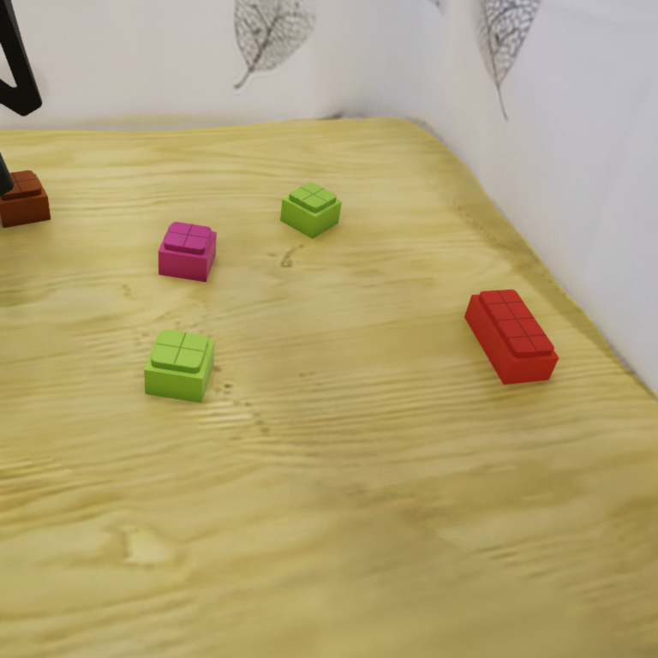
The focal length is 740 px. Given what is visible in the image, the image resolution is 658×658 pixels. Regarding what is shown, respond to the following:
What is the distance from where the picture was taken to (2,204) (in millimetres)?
492

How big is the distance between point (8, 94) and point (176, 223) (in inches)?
4.92

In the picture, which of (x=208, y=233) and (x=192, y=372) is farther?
(x=208, y=233)

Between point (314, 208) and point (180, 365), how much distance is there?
186mm

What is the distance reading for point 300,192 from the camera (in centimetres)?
54.3

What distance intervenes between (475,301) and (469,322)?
1.7cm

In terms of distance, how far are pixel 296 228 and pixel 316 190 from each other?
3.2 cm

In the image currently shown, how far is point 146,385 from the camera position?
403 mm

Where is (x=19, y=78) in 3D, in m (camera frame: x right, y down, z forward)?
(-0.174, -0.141, 0.416)

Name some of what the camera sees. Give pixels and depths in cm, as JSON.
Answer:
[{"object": "pink square brick", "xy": [191, 244], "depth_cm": 47.7}, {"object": "long red brick", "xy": [507, 326], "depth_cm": 45.6}, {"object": "green square brick", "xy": [171, 377], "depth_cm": 39.8}]

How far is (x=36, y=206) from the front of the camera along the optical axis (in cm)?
50.5

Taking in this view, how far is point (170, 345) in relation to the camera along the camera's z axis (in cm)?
40.5

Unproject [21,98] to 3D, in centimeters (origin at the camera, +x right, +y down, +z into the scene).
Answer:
(-17.6, -13.2, 42.4)

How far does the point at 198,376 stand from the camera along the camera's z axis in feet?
1.302

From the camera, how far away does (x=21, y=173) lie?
513 millimetres

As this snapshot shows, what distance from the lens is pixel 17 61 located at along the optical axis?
1.347 feet

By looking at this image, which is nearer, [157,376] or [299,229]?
[157,376]
